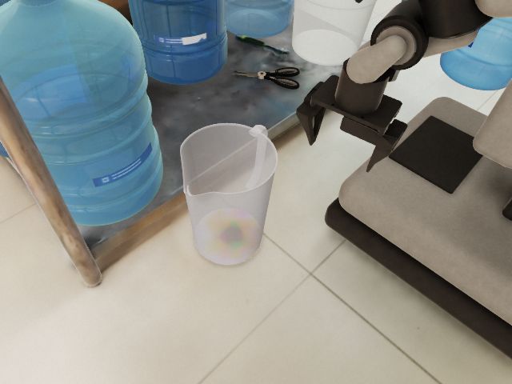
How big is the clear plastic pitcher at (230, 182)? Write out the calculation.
Physical size: about 30.5 cm
Edges: (225, 123), (239, 263)
Apparent size = sqrt((239 - 225)^2 + (263 - 123)^2) = 141 px
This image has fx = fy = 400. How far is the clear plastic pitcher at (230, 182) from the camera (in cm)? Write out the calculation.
Depth = focal length * physical size / apparent size = 400 * 30.5 / 141 = 86.5 cm
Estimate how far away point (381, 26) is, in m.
0.40
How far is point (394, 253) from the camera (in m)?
0.81
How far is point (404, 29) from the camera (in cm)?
39.0
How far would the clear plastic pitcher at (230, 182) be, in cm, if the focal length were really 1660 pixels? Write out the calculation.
Depth = focal length * physical size / apparent size = 1660 * 30.5 / 141 = 359.1 cm
